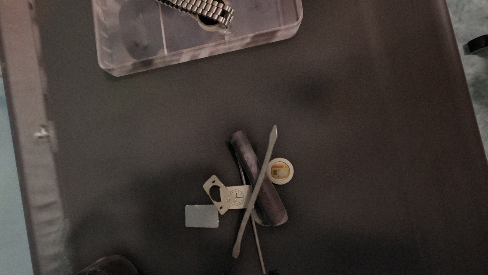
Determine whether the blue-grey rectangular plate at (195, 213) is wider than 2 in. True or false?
False
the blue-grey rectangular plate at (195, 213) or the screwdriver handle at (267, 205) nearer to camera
screwdriver handle
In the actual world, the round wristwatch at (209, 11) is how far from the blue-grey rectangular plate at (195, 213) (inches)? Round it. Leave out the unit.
7
